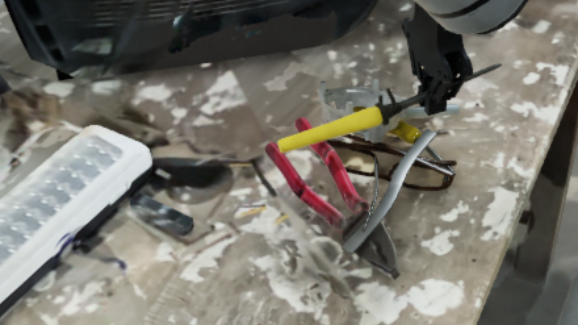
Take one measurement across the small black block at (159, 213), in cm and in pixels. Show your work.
Real span ≈ 6.7 cm
Edges: (131, 200), (192, 229)
Span in the image = √((192 - 131)² + (229 - 200)²) = 68 px
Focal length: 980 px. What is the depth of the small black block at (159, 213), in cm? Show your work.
Depth = focal length · real span / span in the image = 980 · 6.7 / 68 = 96.6 cm
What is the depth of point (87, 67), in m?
1.069
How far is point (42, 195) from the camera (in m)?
0.929
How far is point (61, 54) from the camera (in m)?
1.050
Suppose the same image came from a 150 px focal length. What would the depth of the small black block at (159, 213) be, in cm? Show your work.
Depth = focal length · real span / span in the image = 150 · 6.7 / 68 = 14.8 cm
